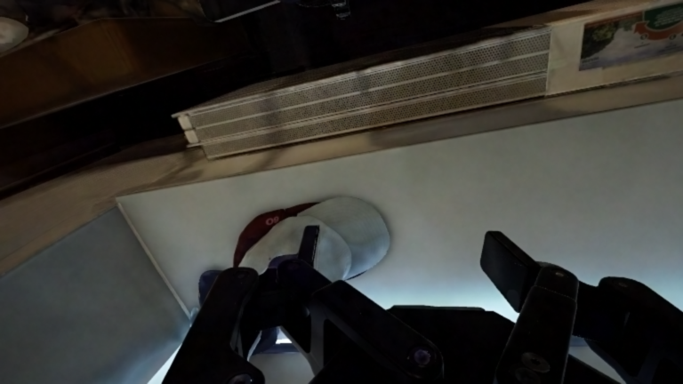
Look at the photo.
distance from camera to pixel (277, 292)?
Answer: 10.8cm
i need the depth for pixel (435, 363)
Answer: 6.6cm
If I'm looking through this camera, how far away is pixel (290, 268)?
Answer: 11.0cm
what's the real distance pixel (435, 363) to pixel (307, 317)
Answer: 6.3cm
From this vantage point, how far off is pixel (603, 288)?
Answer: 10.5cm
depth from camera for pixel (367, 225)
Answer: 52.1cm
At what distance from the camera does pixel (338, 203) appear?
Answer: 51.7cm
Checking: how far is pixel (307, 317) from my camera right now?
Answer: 11.8cm
